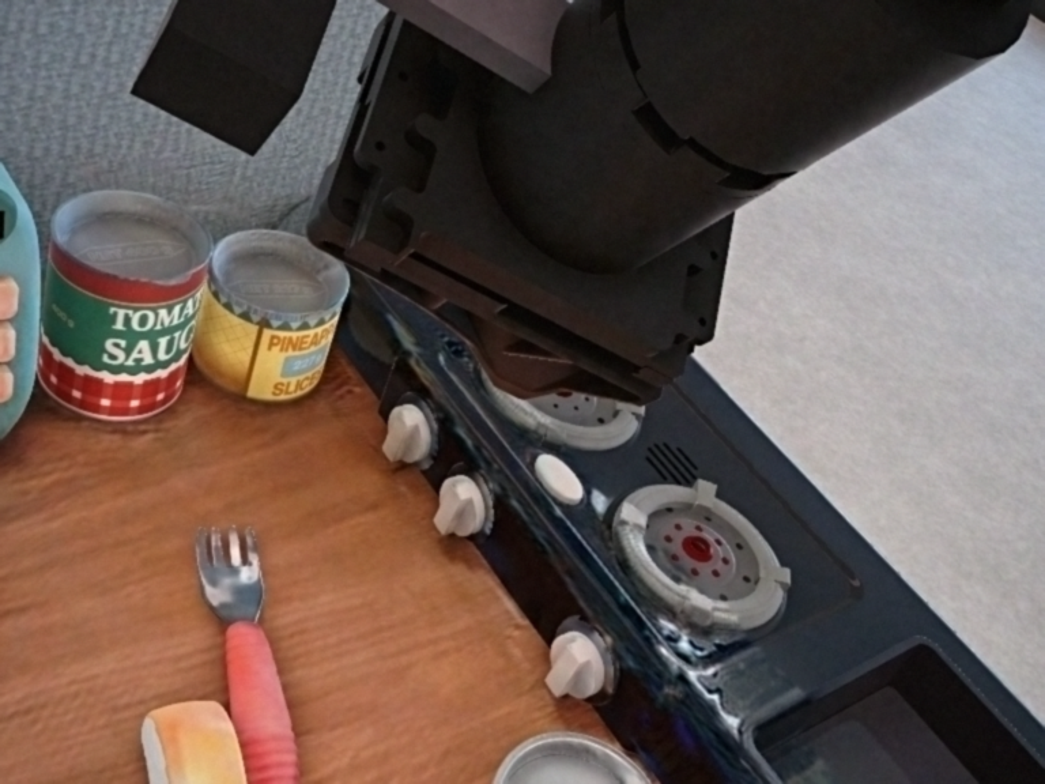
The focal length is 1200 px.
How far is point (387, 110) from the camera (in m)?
0.267
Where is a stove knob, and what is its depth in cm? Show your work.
Pixel: (574, 655)
Edges: (573, 696), (577, 631)
Apparent size = √((577 − 573)² + (696 − 631)²) = 65 px
True size ≈ 2.9 cm
Depth = focal length × true size / apparent size = 1200 × 2.9 / 65 = 53.5 cm
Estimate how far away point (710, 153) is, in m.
0.231
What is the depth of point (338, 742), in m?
0.461
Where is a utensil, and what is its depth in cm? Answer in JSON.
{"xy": [223, 588], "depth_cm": 49.2}
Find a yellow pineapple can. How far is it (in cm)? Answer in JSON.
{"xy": [298, 355], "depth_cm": 57.0}
